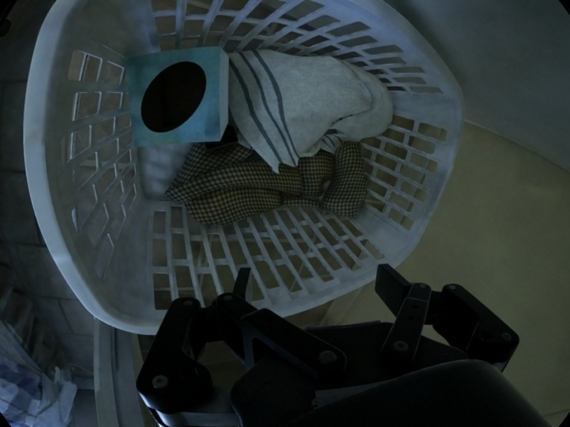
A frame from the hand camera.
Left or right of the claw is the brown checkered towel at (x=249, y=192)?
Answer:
left
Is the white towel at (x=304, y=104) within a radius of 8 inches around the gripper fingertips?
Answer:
no
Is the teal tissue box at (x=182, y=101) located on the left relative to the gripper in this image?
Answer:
yes
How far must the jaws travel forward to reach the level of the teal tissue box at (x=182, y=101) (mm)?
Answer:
around 219 millimetres
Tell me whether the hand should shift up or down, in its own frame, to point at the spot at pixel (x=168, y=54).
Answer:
up
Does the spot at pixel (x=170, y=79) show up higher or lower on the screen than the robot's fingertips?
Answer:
higher
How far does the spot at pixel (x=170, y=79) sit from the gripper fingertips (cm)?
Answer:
around 36.4 centimetres
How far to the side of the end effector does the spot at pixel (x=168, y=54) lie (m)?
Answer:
left 0.145 metres
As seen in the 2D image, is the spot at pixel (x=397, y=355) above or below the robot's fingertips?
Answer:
below
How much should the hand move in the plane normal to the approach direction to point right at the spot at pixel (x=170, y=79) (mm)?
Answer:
left 199 millimetres, up 228 millimetres
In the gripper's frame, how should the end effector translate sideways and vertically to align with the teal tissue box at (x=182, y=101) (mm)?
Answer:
left 181 millimetres, up 191 millimetres
